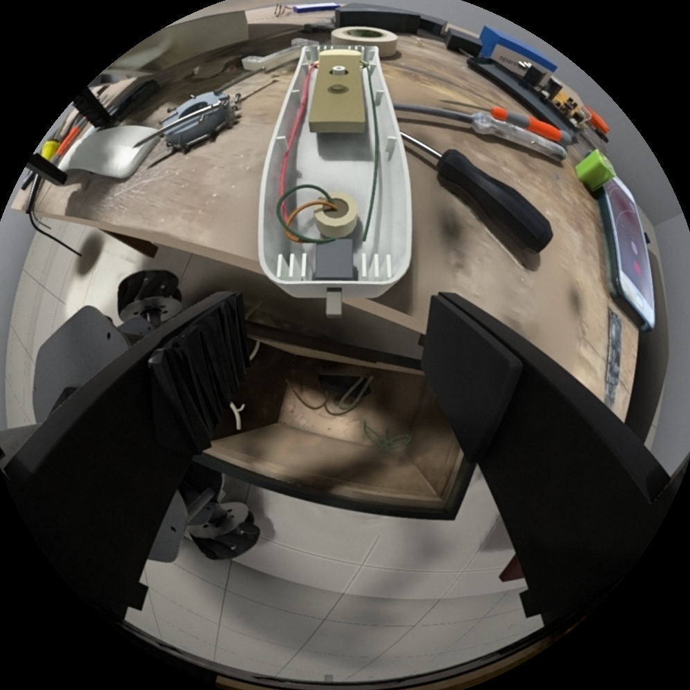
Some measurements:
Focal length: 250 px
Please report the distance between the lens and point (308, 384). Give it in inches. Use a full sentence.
The distance between the lens and point (308, 384) is 23.4 inches.

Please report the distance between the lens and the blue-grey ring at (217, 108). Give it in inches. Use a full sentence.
The distance between the lens and the blue-grey ring at (217, 108) is 3.6 inches.

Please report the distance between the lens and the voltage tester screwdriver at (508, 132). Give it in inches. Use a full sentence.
The distance between the lens and the voltage tester screwdriver at (508, 132) is 3.9 inches.

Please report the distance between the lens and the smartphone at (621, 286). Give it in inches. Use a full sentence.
The distance between the lens and the smartphone at (621, 286) is 3.7 inches.

